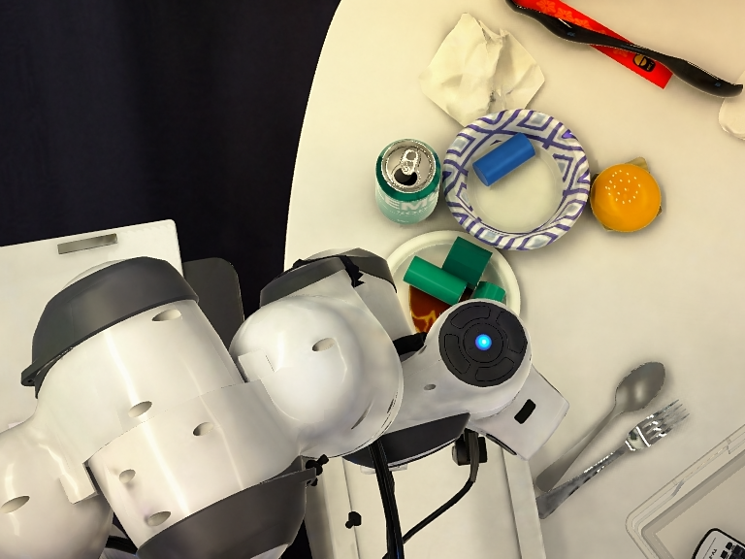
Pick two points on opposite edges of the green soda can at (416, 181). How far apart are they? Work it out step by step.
Real span: about 6.4 cm
Endpoints: (375, 181), (440, 181)
Span in the image = 440 - 375 = 65 px
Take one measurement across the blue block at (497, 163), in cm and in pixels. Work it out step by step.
Real span: about 6.5 cm
Endpoints: (478, 176), (530, 141)
Span in the image = sqrt((530 - 478)^2 + (176 - 141)^2) = 63 px
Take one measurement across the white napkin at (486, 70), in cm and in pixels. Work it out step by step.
Real span: about 11.0 cm
Endpoints: (452, 117), (512, 36)
Span in the image = sqrt((512 - 452)^2 + (117 - 36)^2) = 101 px
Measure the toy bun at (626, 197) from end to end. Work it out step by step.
Real span: about 7.2 cm
Endpoints: (591, 197), (660, 197)
Span in the image = 660 - 591 = 69 px
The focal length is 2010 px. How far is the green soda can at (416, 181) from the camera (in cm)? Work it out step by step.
Depth = focal length * real span / span in the image = 2010 * 6.4 / 65 = 197.9 cm
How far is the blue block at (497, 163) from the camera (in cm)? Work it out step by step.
Depth = focal length * real span / span in the image = 2010 * 6.5 / 63 = 207.4 cm
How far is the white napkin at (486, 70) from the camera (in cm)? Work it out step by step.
Depth = focal length * real span / span in the image = 2010 * 11.0 / 101 = 218.9 cm
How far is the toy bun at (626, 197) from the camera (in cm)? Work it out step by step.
Depth = focal length * real span / span in the image = 2010 * 7.2 / 69 = 209.7 cm
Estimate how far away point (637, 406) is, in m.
2.055
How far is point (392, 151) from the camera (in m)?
1.993
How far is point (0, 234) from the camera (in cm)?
286.7
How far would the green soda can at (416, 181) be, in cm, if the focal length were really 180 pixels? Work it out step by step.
Depth = focal length * real span / span in the image = 180 * 6.4 / 65 = 17.7 cm
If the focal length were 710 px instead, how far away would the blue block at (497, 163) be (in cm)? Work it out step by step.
Depth = focal length * real span / span in the image = 710 * 6.5 / 63 = 73.3 cm
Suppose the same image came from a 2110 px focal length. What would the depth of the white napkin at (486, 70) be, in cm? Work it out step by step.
Depth = focal length * real span / span in the image = 2110 * 11.0 / 101 = 229.8 cm
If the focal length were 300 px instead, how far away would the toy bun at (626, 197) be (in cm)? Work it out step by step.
Depth = focal length * real span / span in the image = 300 * 7.2 / 69 = 31.3 cm
